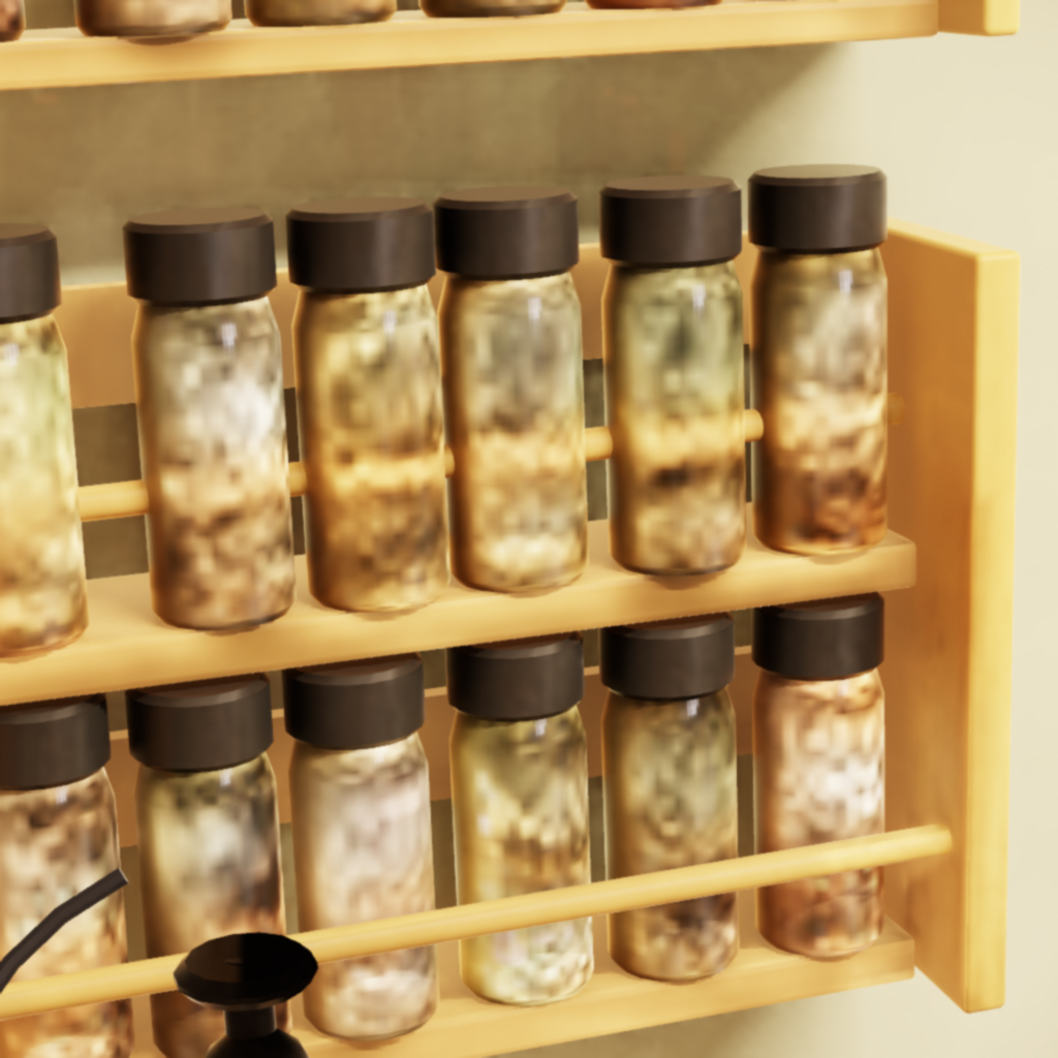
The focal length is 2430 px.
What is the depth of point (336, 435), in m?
0.67
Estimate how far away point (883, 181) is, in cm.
70.4
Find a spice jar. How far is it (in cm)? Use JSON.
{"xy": [794, 467], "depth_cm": 71.5}
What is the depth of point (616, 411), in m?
0.70
